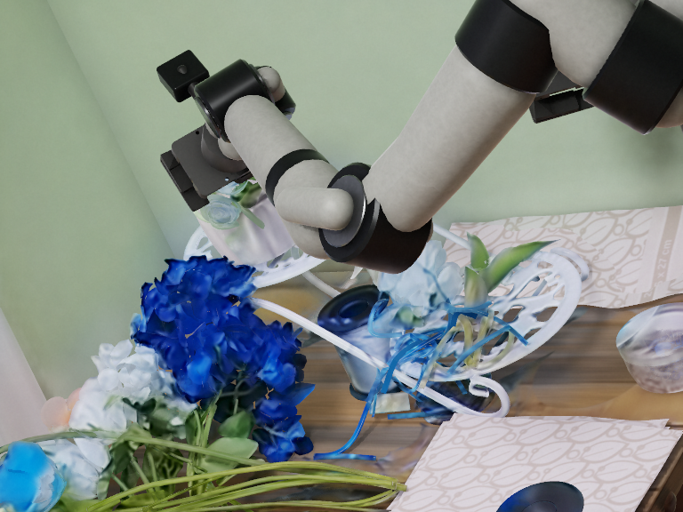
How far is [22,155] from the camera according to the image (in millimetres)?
2894

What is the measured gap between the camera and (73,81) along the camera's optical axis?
116.92 inches

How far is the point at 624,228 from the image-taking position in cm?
268.6

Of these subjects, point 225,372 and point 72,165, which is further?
point 72,165

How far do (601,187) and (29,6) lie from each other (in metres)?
0.73

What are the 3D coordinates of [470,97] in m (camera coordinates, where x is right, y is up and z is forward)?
(0.104, 0.129, 1.987)

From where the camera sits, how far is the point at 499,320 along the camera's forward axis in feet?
8.49

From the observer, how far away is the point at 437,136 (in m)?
2.01

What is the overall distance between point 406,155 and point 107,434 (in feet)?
2.30

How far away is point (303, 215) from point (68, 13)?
2.985 feet

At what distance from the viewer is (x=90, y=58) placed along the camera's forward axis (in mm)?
2962

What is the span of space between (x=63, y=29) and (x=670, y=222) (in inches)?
31.16

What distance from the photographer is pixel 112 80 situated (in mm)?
2968

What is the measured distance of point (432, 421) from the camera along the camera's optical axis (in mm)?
2610

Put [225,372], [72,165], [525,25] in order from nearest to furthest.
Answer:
1. [525,25]
2. [225,372]
3. [72,165]

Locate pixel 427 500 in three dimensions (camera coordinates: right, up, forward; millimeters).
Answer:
(87, -248, 2474)

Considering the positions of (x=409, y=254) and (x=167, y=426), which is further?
(x=167, y=426)

